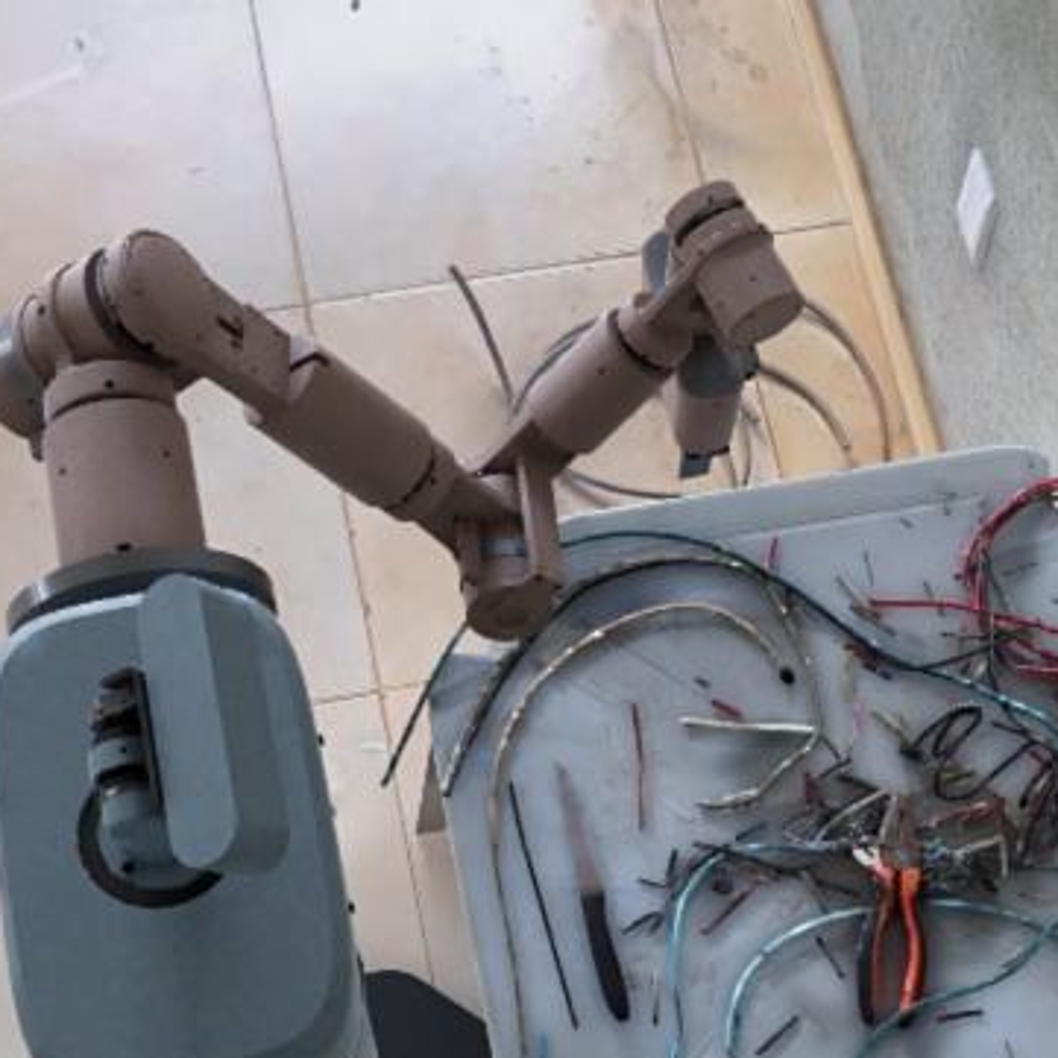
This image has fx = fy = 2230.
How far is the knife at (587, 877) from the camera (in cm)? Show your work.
Physical size ≈ 22.8 cm
Opposite edges: (561, 762), (620, 1022)
Size in pixels = sqrt((620 - 561)^2 + (1022 - 762)^2) = 267 px
Depth = focal length * physical size / size in pixels = 2230 * 22.8 / 267 = 190.4 cm
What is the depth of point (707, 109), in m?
2.95
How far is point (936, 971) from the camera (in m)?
1.82
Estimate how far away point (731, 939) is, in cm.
182.1
